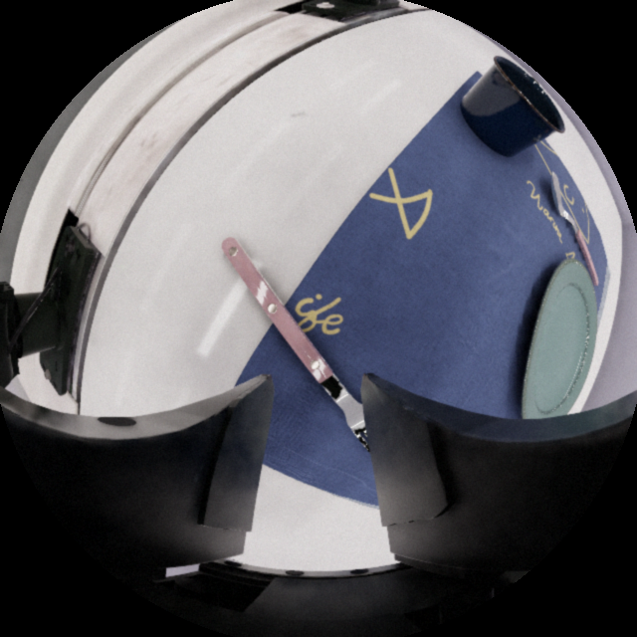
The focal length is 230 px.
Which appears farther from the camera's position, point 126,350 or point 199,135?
point 126,350

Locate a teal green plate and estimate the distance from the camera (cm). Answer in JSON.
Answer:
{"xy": [571, 284], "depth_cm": 14.3}

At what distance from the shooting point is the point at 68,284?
12.4 centimetres

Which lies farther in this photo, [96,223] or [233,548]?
[96,223]

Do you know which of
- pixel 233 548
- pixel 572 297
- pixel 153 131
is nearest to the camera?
pixel 233 548

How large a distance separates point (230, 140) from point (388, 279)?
168 millimetres

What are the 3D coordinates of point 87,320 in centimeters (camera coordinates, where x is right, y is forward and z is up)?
(-24.2, 14.9, -0.3)

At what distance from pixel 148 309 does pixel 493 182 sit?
12.90 inches

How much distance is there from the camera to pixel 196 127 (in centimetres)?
13.7

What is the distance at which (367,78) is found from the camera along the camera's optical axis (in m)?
0.13

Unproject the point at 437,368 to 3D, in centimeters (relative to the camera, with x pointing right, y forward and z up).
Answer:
(9.5, 16.1, -4.0)

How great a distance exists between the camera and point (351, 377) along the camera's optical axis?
15.9 centimetres

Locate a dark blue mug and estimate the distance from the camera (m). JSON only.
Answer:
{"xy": [482, 124], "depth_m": 0.117}

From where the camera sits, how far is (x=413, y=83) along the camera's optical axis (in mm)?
128

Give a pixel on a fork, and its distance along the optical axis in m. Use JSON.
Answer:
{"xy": [278, 318], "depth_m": 0.143}

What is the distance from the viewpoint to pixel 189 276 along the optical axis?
147 mm

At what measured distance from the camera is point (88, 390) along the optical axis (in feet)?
0.51

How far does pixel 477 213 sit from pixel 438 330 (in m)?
0.11

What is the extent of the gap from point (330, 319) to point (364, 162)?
4.81 inches

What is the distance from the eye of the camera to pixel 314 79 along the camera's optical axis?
0.13 m
